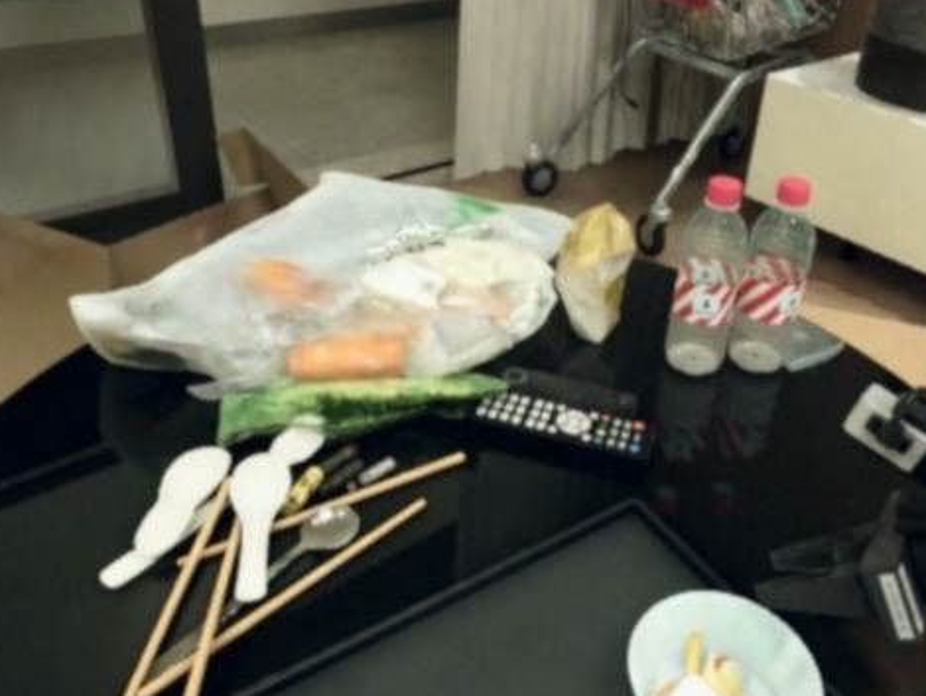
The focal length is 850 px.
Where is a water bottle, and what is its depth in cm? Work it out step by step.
Position in the image: (706, 320)
Opposite edges: (675, 282), (736, 292)
Apparent size = √((736 − 675)² + (292 − 282)²) = 62 px
Actual size ≈ 5.9 cm
Depth = focal length × actual size ÷ apparent size = 850 × 5.9 ÷ 62 = 80.9 cm
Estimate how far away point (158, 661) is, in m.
0.55
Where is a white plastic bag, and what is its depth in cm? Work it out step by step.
Position in the image: (276, 280)
Opposite edges: (71, 306), (553, 256)
Apparent size = √((553 − 71)² + (306 − 256)²) = 485 px
Actual size ≈ 45.7 cm
Depth = focal length × actual size ÷ apparent size = 850 × 45.7 ÷ 485 = 80.1 cm
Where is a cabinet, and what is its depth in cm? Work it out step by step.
Position in the image: (903, 217)
Opposite edges: (857, 242), (897, 114)
Apparent size = √((897 − 857)² + (242 − 114)²) = 134 px
Actual size ≈ 29.4 cm
Depth = focal length × actual size ÷ apparent size = 850 × 29.4 ÷ 134 = 186.5 cm
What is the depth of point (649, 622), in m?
0.55
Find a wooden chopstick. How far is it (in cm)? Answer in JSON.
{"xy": [196, 671], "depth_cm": 52.3}
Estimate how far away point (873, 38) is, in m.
1.77
